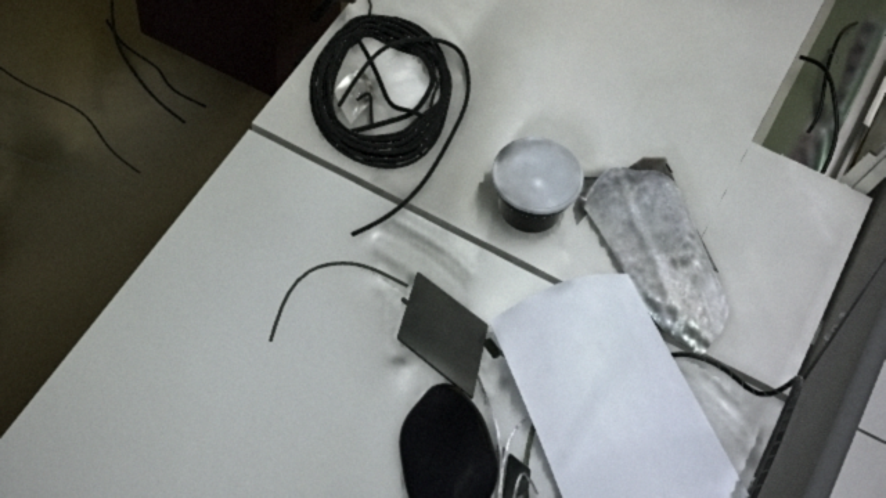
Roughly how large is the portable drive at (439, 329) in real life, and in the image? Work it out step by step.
Physical span ≈ 12.9 cm
Opposite edges: (400, 299), (480, 362)
Span in the image = √((480 − 400)² + (362 − 299)²) = 102 px
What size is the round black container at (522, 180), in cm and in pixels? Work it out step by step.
Physical span ≈ 12.1 cm
Opposite edges: (502, 217), (563, 145)
Span in the image = √((563 − 502)² + (217 − 145)²) = 94 px
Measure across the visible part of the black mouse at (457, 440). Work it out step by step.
Physical span ≈ 10.9 cm
Opposite edges: (398, 440), (492, 440)
Span in the image = 492 − 398 = 94 px
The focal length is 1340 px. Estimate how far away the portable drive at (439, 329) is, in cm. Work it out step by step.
Distance from the camera = focal length × physical span ÷ span in the image = 1340 × 12.9 ÷ 102 = 169.5 cm
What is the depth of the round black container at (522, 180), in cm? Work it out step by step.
Distance from the camera = focal length × physical span ÷ span in the image = 1340 × 12.1 ÷ 94 = 172.5 cm
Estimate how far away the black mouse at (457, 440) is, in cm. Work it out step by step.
Distance from the camera = focal length × physical span ÷ span in the image = 1340 × 10.9 ÷ 94 = 155.4 cm
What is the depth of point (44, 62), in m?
2.730
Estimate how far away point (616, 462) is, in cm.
156.1
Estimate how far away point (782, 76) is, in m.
1.913
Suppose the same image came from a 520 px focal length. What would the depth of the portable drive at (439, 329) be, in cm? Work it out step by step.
Distance from the camera = focal length × physical span ÷ span in the image = 520 × 12.9 ÷ 102 = 65.8 cm
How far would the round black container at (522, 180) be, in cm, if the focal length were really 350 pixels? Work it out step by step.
Distance from the camera = focal length × physical span ÷ span in the image = 350 × 12.1 ÷ 94 = 45.1 cm
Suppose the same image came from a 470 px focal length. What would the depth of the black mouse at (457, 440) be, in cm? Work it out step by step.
Distance from the camera = focal length × physical span ÷ span in the image = 470 × 10.9 ÷ 94 = 54.5 cm
